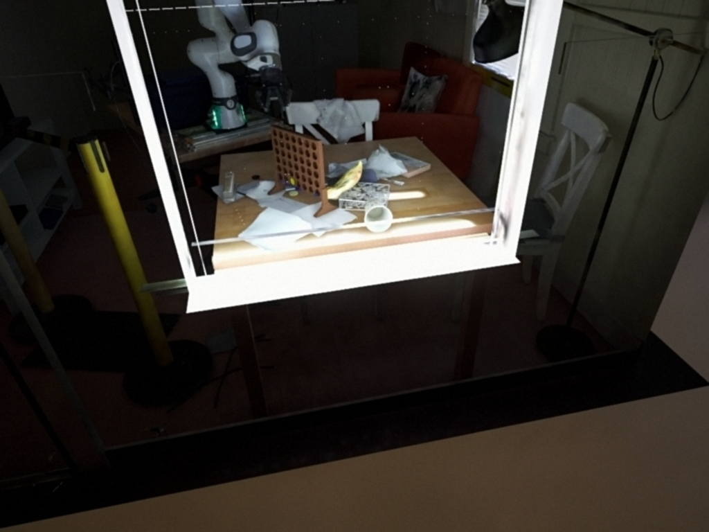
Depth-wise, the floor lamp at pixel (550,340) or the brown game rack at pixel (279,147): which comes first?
brown game rack
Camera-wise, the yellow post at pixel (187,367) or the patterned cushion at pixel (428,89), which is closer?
yellow post
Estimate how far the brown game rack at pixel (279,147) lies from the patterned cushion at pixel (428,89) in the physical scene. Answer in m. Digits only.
1.72
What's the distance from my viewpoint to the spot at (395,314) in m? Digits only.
2.27
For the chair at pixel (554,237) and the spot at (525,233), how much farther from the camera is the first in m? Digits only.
0.45
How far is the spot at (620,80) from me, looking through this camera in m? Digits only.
1.82
